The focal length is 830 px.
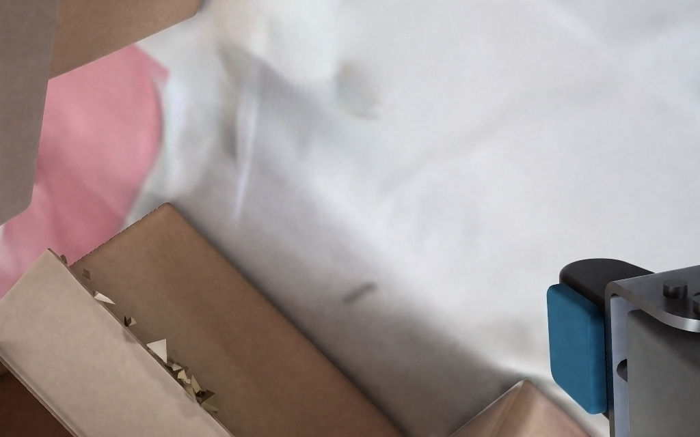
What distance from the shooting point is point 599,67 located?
0.328m

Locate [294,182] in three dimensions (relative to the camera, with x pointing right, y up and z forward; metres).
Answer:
(-0.029, 0.019, 0.437)

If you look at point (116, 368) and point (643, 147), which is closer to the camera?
point (643, 147)

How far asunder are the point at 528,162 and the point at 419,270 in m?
0.089

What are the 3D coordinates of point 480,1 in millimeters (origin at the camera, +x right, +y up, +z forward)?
(53, 89, 340)

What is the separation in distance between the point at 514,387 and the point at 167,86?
0.798 feet

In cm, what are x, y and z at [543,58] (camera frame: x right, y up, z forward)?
(7.9, 6.5, 33.8)

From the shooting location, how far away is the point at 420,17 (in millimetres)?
357

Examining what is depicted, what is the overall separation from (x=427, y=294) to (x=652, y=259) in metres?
0.117

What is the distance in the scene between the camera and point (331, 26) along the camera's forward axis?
38.2cm

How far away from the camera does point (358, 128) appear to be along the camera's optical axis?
0.400 metres

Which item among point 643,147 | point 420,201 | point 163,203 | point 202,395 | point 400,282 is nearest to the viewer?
point 643,147

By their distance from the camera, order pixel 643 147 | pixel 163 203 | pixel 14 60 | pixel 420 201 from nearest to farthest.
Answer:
pixel 14 60, pixel 643 147, pixel 420 201, pixel 163 203

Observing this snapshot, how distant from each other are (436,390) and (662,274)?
323mm

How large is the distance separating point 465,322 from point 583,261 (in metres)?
0.256

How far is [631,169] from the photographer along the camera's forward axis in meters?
0.340

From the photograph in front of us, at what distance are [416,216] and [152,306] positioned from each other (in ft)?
0.498

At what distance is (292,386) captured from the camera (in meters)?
0.461

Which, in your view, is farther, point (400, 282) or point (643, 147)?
point (400, 282)

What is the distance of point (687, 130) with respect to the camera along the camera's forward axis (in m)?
0.322

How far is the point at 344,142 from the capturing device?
1.341ft

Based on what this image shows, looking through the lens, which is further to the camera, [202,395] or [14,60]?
[202,395]

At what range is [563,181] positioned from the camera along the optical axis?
0.358 meters
